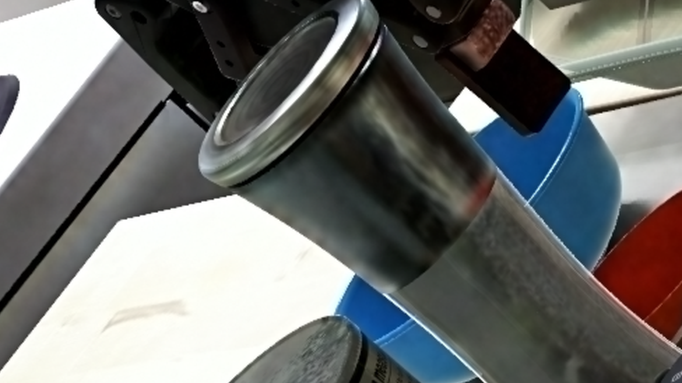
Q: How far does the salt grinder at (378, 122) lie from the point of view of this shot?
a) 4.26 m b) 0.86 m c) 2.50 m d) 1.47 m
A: d
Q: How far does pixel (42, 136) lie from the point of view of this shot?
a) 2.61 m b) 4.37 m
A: a
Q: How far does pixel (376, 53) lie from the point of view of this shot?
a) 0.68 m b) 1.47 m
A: b
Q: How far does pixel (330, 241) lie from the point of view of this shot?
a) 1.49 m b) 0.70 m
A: a
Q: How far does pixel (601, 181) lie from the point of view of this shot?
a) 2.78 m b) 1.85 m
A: b
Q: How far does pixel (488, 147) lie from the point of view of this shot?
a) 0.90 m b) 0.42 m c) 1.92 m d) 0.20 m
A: c
